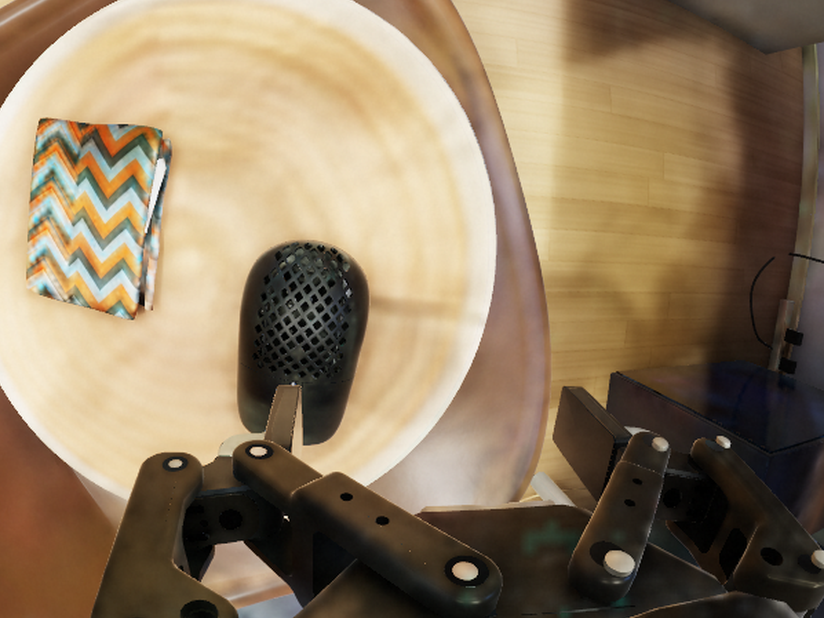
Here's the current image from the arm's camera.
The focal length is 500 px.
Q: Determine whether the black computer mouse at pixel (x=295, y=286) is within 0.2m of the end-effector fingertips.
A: yes
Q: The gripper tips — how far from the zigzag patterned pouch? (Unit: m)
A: 0.182m
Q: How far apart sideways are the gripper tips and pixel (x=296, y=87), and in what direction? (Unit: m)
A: left: 0.050m
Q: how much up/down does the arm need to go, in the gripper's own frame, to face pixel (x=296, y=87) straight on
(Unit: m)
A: up: 0.119m
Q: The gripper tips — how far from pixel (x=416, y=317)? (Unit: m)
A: 0.108m
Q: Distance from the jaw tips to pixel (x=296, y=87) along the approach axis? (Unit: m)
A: 0.107m
